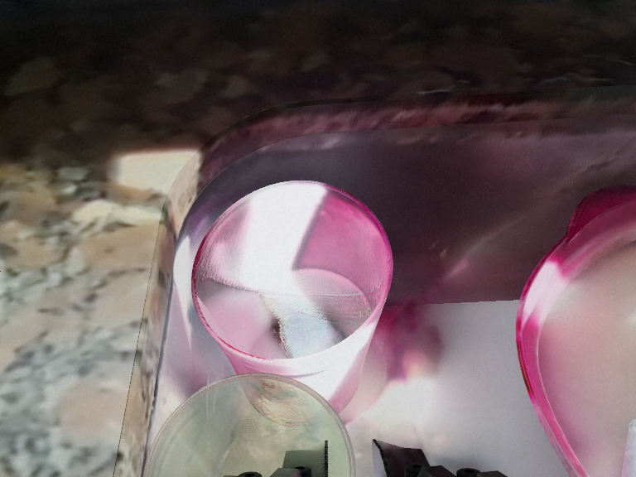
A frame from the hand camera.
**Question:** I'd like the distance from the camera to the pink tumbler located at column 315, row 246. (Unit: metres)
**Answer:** About 0.312m.

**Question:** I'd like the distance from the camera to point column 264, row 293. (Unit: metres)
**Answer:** About 0.333m.

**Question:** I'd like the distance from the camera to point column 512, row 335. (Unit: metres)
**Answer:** About 0.348m.

